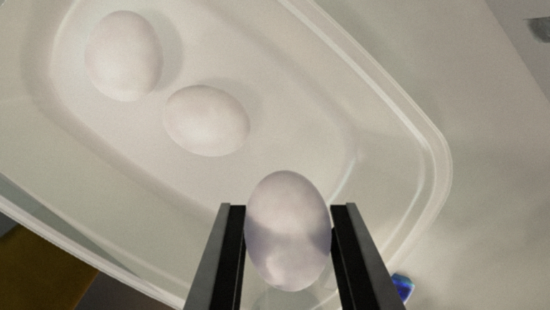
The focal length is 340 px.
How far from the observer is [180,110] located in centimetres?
19.1

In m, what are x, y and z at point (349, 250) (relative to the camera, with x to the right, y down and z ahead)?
(0.030, 0.038, 0.136)

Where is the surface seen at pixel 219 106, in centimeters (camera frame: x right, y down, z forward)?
(-3.1, -2.7, 19.2)

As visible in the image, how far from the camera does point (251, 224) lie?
6.01 inches

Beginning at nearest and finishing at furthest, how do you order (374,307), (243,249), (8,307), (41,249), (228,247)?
(374,307) → (228,247) → (243,249) → (8,307) → (41,249)

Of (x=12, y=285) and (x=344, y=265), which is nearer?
(x=344, y=265)

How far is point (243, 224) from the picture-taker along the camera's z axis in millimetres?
150

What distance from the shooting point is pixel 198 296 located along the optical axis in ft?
0.38

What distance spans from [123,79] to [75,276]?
0.54m

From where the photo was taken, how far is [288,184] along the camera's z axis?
152 millimetres

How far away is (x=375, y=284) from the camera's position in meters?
0.12

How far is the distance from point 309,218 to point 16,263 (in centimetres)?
55.6

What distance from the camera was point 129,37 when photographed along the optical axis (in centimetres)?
17.9

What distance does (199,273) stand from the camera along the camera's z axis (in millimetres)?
124

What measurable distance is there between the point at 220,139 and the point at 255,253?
0.232 feet

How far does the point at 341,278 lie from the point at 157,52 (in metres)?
0.15

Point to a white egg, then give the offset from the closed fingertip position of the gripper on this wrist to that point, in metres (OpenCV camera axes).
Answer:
[289,234], offset (0.000, 0.001, -0.025)

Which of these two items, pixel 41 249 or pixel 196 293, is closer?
pixel 196 293
